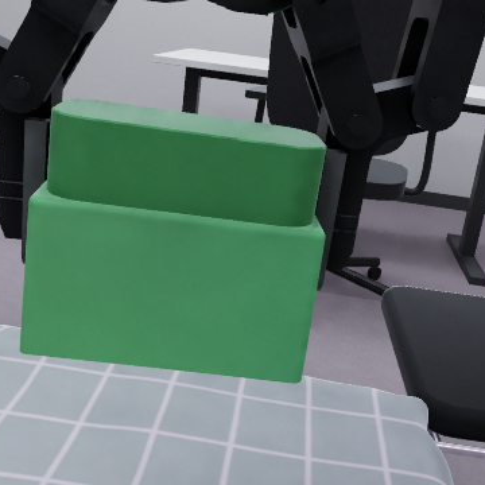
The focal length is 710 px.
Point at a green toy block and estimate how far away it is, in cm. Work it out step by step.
Position in the image: (200, 213)
Edges: (27, 223), (321, 255)
Size in pixels = √((321 − 27)² + (255 − 223)²) = 296 px
True size ≈ 6.3 cm
Depth = focal length × true size / size in pixels = 710 × 6.3 / 296 = 15.1 cm
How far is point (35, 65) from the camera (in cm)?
15.9
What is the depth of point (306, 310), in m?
0.16
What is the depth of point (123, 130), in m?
0.14
